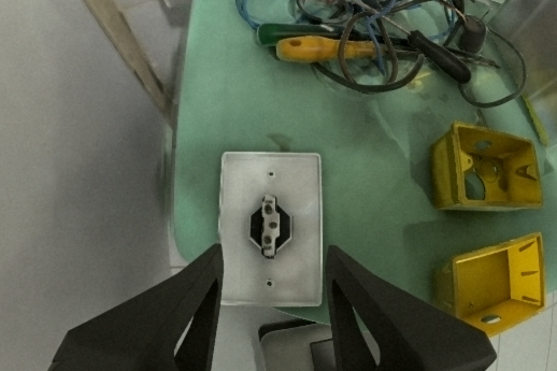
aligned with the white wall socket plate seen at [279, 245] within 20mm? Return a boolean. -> False
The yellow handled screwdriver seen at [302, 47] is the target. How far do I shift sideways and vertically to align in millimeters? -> right 25, then up 83
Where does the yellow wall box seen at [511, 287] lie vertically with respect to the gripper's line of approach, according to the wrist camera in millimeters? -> down 96
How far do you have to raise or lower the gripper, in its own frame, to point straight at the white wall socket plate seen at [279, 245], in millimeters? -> down 47
